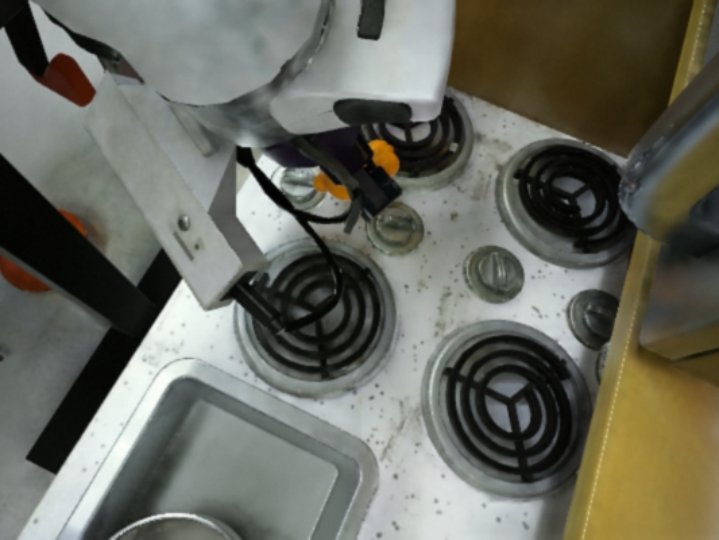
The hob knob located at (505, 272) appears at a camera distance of 39.8 cm.
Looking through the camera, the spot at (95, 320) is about 91.7 cm away.
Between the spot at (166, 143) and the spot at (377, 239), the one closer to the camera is the spot at (166, 143).
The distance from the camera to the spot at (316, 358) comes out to 35.8 cm.
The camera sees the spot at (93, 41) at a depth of 37.0 cm.
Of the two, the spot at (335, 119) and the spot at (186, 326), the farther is the spot at (186, 326).
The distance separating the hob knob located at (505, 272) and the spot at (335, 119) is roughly 24.7 cm.
